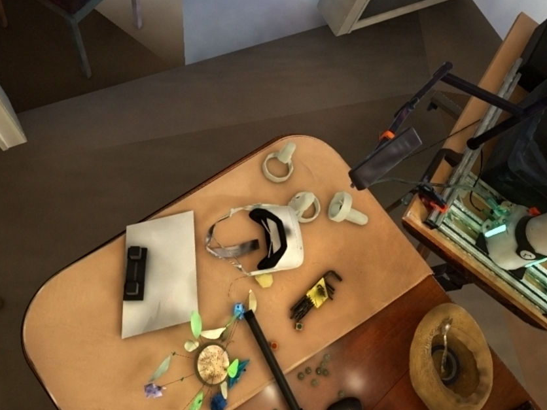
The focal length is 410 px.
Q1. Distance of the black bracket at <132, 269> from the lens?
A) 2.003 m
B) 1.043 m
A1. B) 1.043 m

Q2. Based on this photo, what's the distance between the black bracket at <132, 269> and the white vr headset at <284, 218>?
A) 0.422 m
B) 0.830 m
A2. A) 0.422 m

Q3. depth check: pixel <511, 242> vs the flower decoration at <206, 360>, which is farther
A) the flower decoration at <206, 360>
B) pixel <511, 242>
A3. B) pixel <511, 242>

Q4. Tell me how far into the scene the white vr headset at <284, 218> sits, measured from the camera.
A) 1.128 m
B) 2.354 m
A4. A) 1.128 m

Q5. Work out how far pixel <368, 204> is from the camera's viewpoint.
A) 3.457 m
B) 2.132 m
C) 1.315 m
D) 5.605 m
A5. C) 1.315 m

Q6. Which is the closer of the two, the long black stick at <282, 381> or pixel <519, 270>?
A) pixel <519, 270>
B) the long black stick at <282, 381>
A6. B) the long black stick at <282, 381>

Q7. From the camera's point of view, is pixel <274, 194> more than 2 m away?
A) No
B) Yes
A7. A) No

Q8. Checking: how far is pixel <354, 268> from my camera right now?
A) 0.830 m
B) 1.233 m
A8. B) 1.233 m

